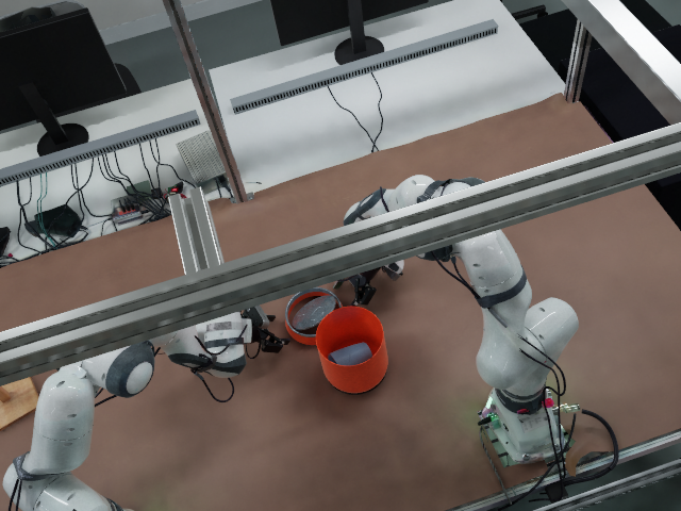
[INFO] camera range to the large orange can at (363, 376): 1.80 m
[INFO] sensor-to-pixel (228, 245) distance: 2.24 m
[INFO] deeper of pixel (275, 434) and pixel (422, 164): pixel (422, 164)
